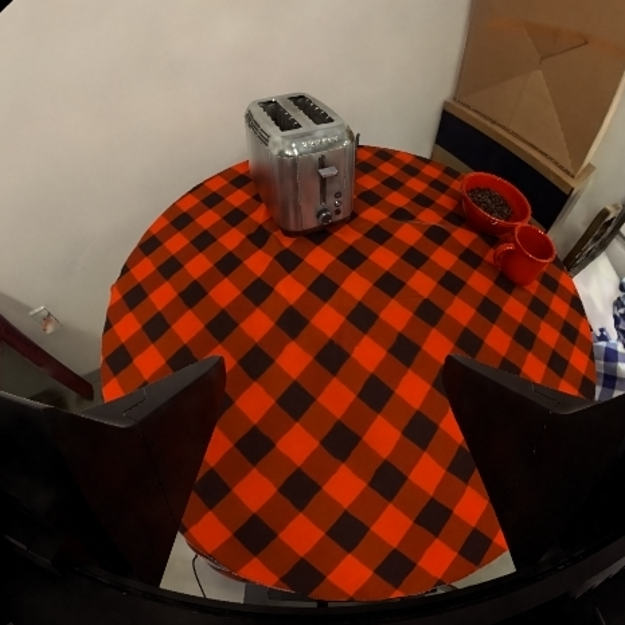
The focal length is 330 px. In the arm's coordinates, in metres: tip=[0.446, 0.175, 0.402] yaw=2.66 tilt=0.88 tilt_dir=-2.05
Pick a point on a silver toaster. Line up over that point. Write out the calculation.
Silver toaster: pixel (289, 180)
Going straight down, the gripper lands at: (314, 459)
Offset right in the image: about -0.038 m
Offset up in the image: about 0.377 m
Image right, in the arm's axes = (cos(yaw), sin(yaw)) = (cos(2.66), sin(2.66)) = (-0.886, 0.463)
Image up, in the arm's axes = (-sin(yaw), cos(yaw)) = (-0.463, -0.886)
Move = offset right * image right + offset up * image up = -0.038 * (-0.886, 0.463) + 0.377 * (-0.463, -0.886) = (-0.141, -0.352) m
New position = tip + move = (0.446, 0.175) + (-0.141, -0.352) = (0.305, -0.177) m
Length of the move = sqrt((-0.141)^2 + (-0.352)^2) = 0.379 m
Already lined up (within 0.02 m)? 0.379 >= 0.02, so no
